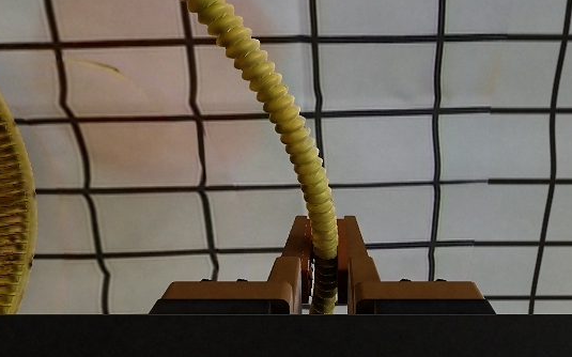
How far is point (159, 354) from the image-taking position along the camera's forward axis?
0.201ft

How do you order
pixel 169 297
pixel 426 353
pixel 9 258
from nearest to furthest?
pixel 426 353, pixel 169 297, pixel 9 258

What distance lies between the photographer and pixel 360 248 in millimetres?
118

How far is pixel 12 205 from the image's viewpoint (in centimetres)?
27.1

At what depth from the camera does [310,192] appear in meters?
0.11

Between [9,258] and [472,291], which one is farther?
[9,258]

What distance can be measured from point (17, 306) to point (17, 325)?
229 mm

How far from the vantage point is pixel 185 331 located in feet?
0.21

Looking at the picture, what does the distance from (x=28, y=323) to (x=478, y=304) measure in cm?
8.3

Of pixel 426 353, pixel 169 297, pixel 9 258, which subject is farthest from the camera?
pixel 9 258

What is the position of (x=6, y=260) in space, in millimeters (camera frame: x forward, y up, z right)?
(266, -53, -177)

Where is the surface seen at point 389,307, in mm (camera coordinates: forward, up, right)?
(73, -26, 21)

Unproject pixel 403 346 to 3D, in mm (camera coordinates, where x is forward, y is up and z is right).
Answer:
(58, -27, 19)

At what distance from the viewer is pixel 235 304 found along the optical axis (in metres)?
0.08

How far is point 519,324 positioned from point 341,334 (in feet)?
0.10

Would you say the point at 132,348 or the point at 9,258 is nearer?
the point at 132,348

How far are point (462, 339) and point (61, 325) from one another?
6.8 centimetres

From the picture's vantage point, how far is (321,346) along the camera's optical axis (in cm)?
6.0

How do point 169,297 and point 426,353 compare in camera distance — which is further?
point 169,297

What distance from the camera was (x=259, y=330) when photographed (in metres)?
0.06

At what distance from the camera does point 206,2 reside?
9.0cm

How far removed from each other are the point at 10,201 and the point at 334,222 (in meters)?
0.25
